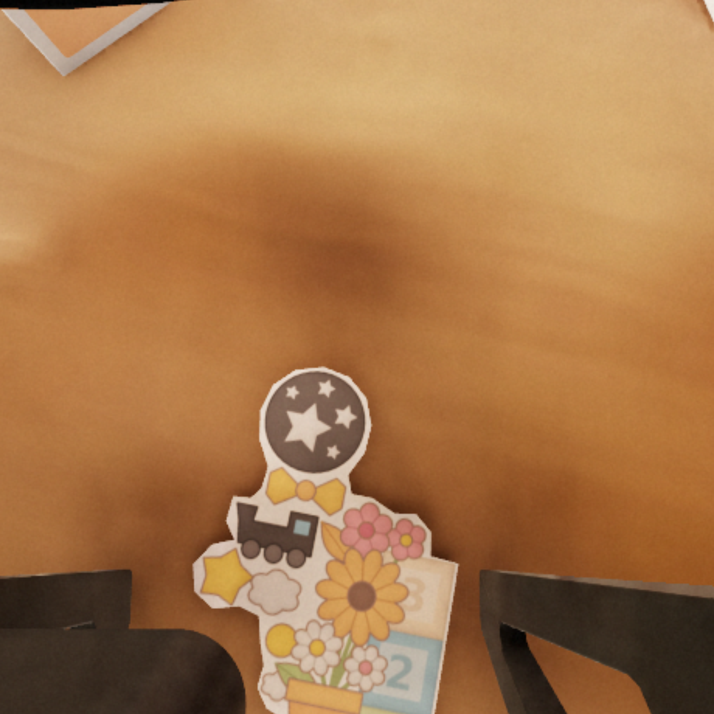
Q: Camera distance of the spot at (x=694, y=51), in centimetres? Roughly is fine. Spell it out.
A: thirteen centimetres
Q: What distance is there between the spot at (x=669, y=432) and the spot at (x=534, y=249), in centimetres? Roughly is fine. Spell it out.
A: seven centimetres
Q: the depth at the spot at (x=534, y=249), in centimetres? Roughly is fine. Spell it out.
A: thirteen centimetres
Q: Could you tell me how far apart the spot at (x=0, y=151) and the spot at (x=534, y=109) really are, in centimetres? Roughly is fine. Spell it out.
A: seventeen centimetres
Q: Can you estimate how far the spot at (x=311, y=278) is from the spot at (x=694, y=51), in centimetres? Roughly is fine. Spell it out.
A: fourteen centimetres
